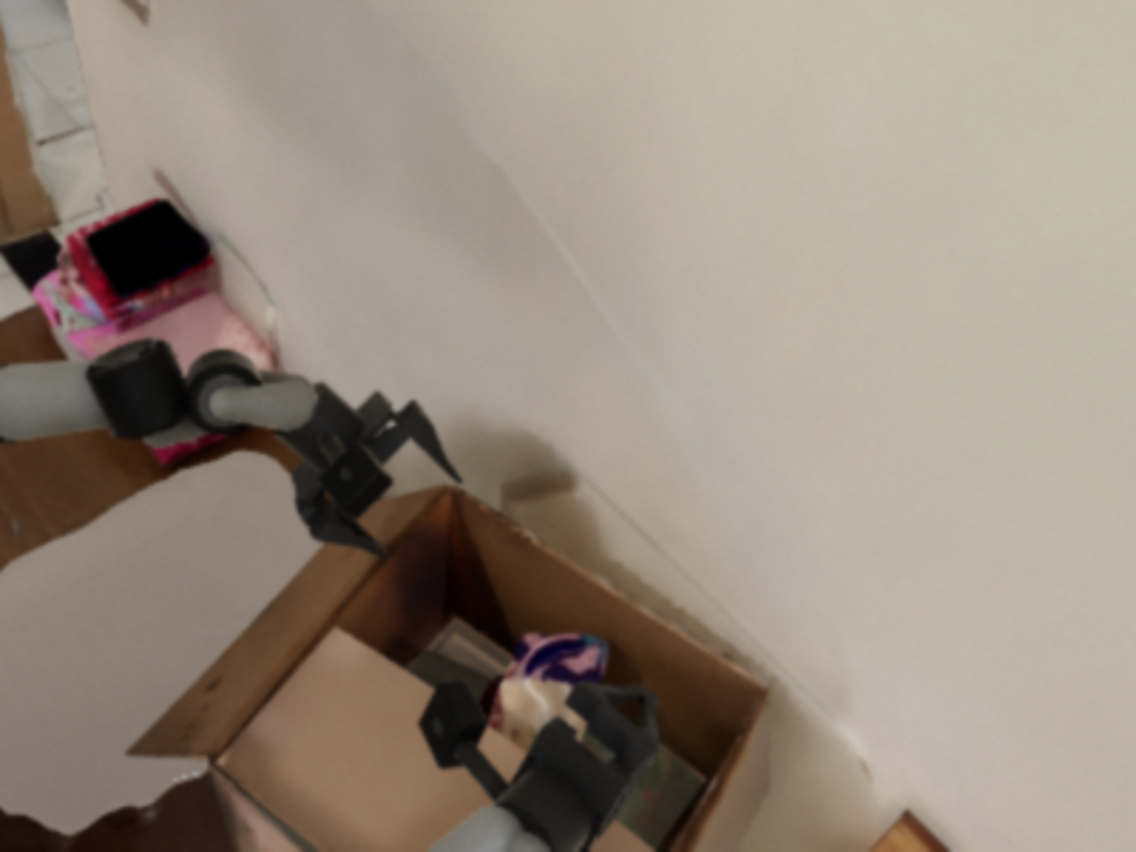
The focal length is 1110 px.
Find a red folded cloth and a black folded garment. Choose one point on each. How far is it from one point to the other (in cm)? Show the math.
Red folded cloth: pixel (80, 245), depth ≈ 149.2 cm
Black folded garment: pixel (140, 265), depth ≈ 145.7 cm
Difference in the image plane ≈ 9.9 cm
Depth difference = 149.2 - 145.7 = 3.5 cm
Total distance = sqrt(difference in the image plane^2 + depth difference^2) = sqrt(9.9^2 + 3.5^2) = 10.5 cm
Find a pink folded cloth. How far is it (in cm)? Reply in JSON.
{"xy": [92, 330], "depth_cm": 148.2}
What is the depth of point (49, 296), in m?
1.512
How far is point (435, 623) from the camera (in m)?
1.181
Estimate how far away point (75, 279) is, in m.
1.475
